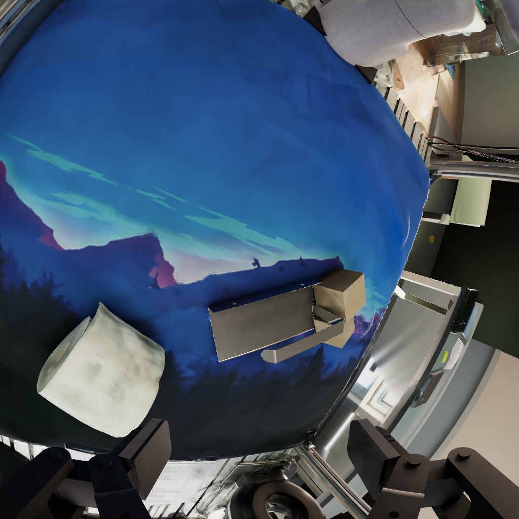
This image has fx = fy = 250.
Which lies nearer to the arm's fingertips, the metal bracket at (281,314) or the white toilet paper at (112,399)? Reply in plain English.
Closest is the white toilet paper.
What lateral offset separates pixel (107,124) from the gripper's fingertips? Reply in plain English.
About 17.0 cm to the left, I think.
left/right distance from the fingertips to pixel (72,319)
Reply in plain English.
From here, 22.8 cm to the left.
Looking at the image, how far left or right of the fingertips is pixel (217,333)? Reply in plain English.
Roughly 5.8 cm to the left.
Tell me how far into the scene pixel (217,333) sits, measured from the camera. Reply in plain English.
Somewhere near 33.7 cm.
